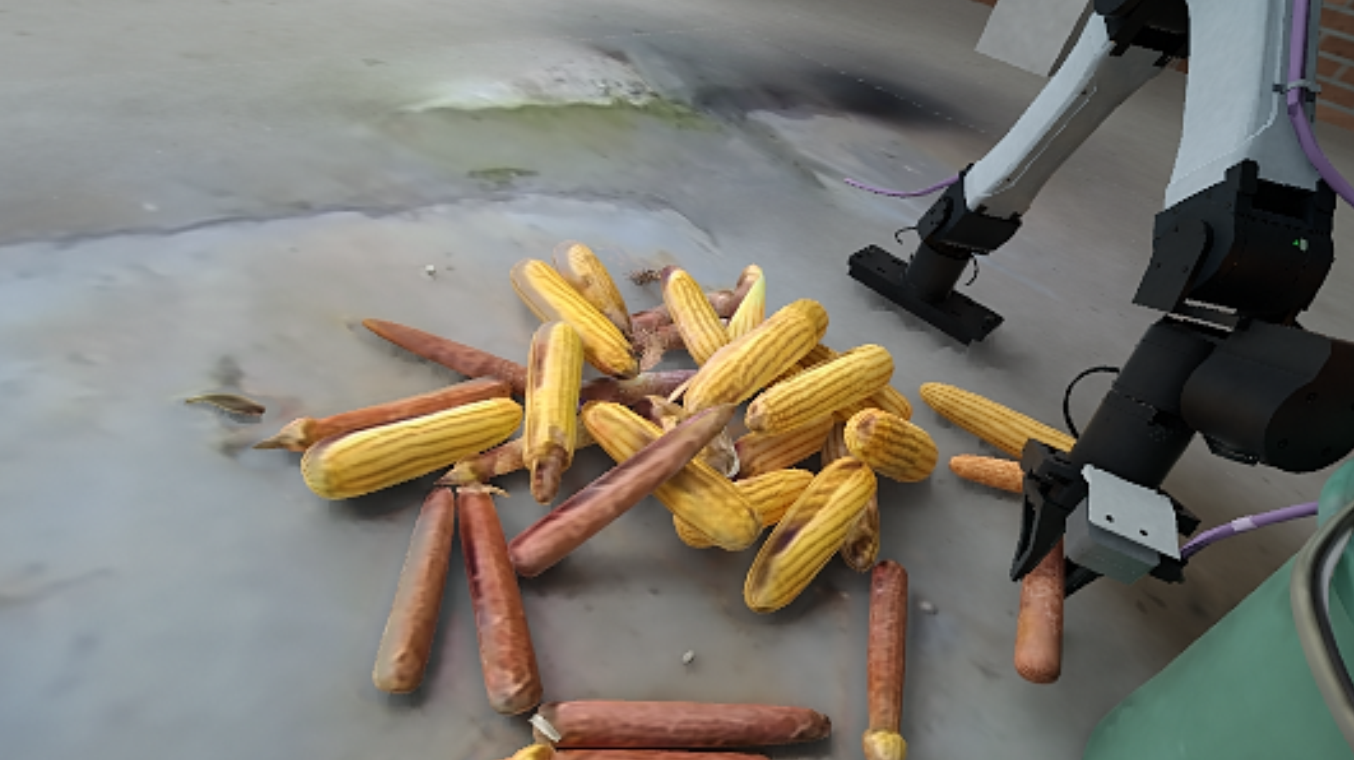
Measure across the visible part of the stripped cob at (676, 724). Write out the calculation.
Real size ~ 19.0 cm
Endpoints: (532, 724), (831, 724)
Size in the image = 831 - 532 = 299 px
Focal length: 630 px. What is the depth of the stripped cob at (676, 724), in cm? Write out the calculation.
Distance = focal length * real size / size in the image = 630 * 19.0 / 299 = 40.0 cm
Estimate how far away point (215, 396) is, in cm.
52.3
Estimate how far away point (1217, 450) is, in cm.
37.5
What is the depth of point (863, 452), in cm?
49.6
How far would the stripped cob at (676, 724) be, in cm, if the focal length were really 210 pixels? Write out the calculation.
Distance = focal length * real size / size in the image = 210 * 19.0 / 299 = 13.3 cm
